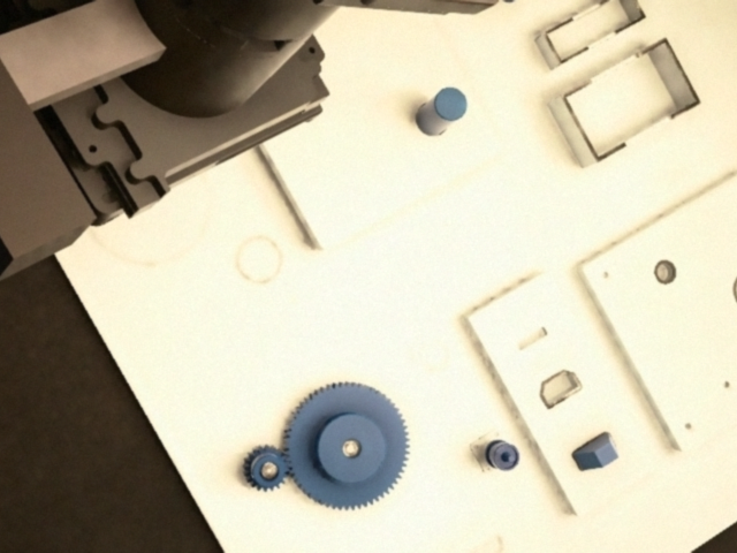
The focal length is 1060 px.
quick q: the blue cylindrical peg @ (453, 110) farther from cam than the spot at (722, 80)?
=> no
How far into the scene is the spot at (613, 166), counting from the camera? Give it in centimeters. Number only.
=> 56.1
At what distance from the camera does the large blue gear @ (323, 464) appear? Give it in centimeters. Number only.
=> 50.4
